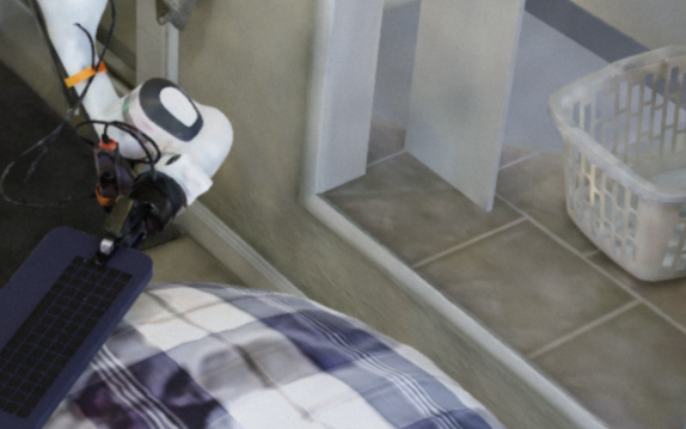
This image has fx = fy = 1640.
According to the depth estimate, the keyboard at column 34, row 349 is 2.21 m from the camera.
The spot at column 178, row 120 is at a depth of 2.45 m.
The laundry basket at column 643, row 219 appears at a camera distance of 2.96 m.
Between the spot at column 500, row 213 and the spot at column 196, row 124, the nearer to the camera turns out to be the spot at column 196, row 124.
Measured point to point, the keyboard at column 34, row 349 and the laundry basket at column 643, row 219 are 1.23 m apart.
